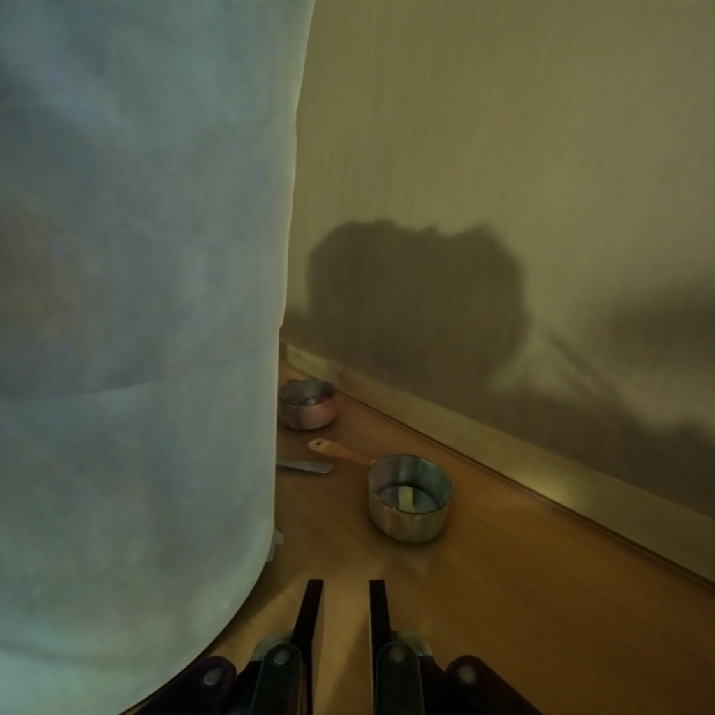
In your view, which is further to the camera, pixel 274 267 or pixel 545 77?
pixel 545 77

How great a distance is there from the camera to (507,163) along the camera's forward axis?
0.23 meters

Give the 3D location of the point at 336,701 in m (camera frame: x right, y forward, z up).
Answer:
(-0.009, 0.131, -0.154)

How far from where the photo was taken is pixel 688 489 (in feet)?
0.59

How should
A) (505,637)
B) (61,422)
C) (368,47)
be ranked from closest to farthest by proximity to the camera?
(61,422) < (505,637) < (368,47)

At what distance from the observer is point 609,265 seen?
0.634 feet

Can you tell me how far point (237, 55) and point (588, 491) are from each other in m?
0.30

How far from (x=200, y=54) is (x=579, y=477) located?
0.30 m

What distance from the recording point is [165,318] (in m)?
0.08

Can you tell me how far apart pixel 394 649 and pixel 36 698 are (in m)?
0.13

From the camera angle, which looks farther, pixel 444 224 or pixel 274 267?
pixel 444 224

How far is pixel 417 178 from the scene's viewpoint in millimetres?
286

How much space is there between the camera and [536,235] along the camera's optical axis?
0.724 feet

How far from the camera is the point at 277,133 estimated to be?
8.3cm

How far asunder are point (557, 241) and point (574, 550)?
0.717 feet

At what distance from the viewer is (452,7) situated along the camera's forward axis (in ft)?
0.79

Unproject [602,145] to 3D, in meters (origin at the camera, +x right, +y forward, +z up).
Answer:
(0.157, 0.187, 0.136)
